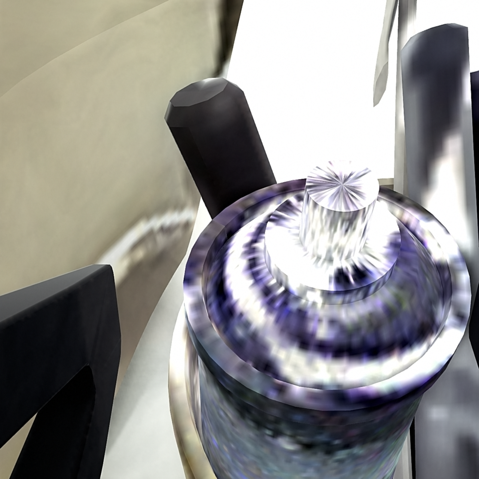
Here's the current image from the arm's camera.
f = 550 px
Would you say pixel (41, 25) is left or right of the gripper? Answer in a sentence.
To bring the tool in line with pixel (41, 25), nudge it left.
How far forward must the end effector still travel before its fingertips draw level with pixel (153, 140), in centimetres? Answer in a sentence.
For the fingertips to be even with pixel (153, 140), the arm must advance 8.5 centimetres.
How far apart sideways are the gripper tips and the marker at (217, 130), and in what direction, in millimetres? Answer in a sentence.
Seen from the wrist camera, the marker at (217, 130) is offset from the fingertips by 11 millimetres left.
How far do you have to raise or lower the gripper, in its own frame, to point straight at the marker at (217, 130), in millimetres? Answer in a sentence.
The up/down offset of the marker at (217, 130) from the tool axis, in the gripper's own frame, is 19 millimetres up.
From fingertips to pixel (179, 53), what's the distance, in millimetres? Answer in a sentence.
The distance separating pixel (179, 53) from the fingertips is 94 millimetres.
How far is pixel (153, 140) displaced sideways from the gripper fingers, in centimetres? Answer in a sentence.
The lateral move that lines the hand up with pixel (153, 140) is 3.2 centimetres left.
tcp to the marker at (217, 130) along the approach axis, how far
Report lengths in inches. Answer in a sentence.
The marker at (217, 130) lies ahead of the gripper tips, along the gripper axis, by 0.7 inches.
